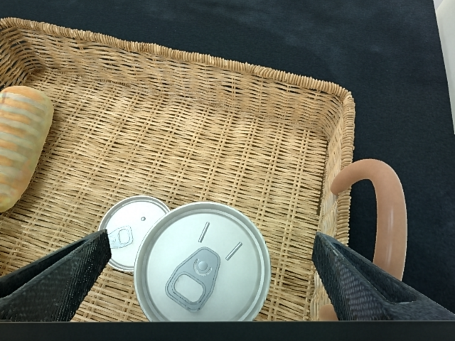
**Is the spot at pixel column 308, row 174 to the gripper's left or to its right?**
right

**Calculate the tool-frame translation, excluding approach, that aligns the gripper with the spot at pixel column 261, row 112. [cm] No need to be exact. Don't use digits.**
right five centimetres; up five centimetres

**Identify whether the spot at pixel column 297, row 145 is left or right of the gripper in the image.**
right

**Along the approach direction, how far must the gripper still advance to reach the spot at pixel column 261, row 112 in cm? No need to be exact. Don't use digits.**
twenty-three centimetres

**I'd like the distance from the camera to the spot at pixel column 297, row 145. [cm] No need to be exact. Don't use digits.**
thirty centimetres

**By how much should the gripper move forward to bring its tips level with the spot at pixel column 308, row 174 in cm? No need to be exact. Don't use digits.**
seventeen centimetres

